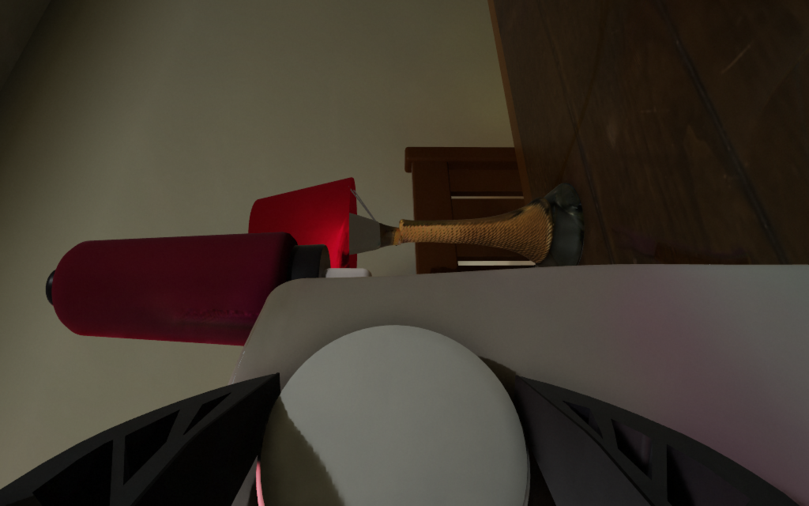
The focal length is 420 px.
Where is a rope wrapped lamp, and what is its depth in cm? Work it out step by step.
Pixel: (552, 232)
Edge pixels: (380, 233), (584, 223)
Apparent size = √((584 - 380)² + (233 - 223)²) = 204 px
Physical size ≈ 28.8 cm
Depth = focal length · physical size / apparent size = 420 · 28.8 / 204 = 59.3 cm
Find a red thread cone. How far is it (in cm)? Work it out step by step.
Pixel: (242, 266)
Edge pixels: (186, 236), (191, 342)
Apparent size = √((191 - 186)² + (342 - 236)²) = 106 px
Physical size ≈ 4.5 cm
Depth = focal length · physical size / apparent size = 420 · 4.5 / 106 = 17.8 cm
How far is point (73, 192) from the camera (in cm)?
148.0
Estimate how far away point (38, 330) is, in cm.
126.2
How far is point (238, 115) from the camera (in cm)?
166.4
